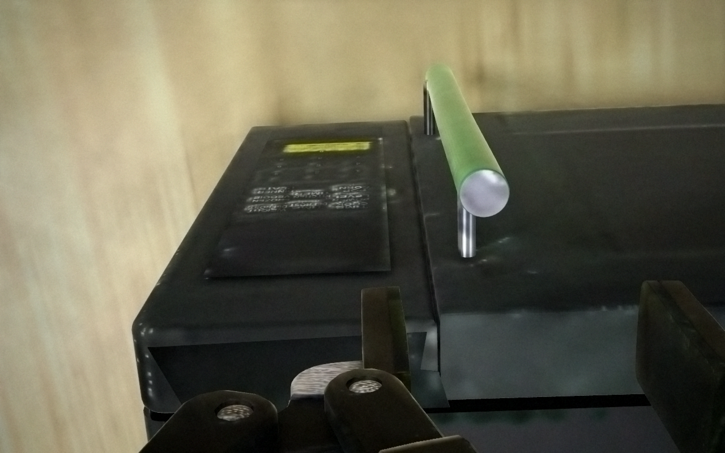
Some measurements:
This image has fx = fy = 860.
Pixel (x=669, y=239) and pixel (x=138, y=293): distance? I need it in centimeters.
33.1
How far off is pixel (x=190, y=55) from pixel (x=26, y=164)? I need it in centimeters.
11.4
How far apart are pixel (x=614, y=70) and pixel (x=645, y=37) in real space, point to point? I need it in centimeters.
2.3
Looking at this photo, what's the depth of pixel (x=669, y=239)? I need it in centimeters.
27.0
